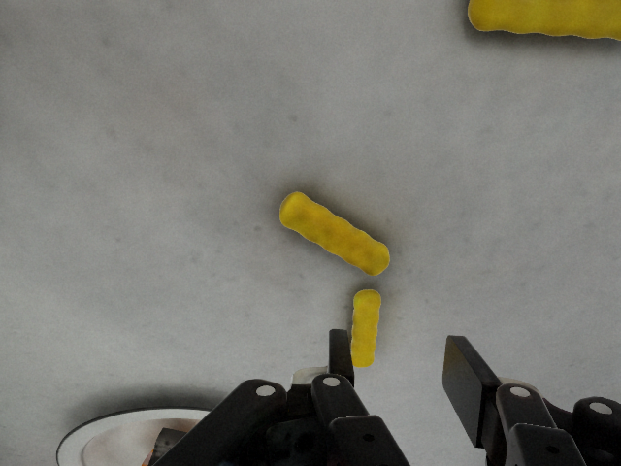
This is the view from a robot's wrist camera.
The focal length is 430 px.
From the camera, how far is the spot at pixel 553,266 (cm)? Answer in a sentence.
The scene depth at the spot at pixel 553,266 is 19.9 centimetres.
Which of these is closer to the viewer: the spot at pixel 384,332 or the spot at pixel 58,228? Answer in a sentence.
Comparing the spot at pixel 384,332 with the spot at pixel 58,228, the nearer to the camera is the spot at pixel 58,228.
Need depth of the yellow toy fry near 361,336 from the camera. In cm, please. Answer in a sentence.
Along the camera's viewing axis, the yellow toy fry near 361,336 is 21.1 centimetres out.
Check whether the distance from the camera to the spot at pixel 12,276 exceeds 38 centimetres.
No
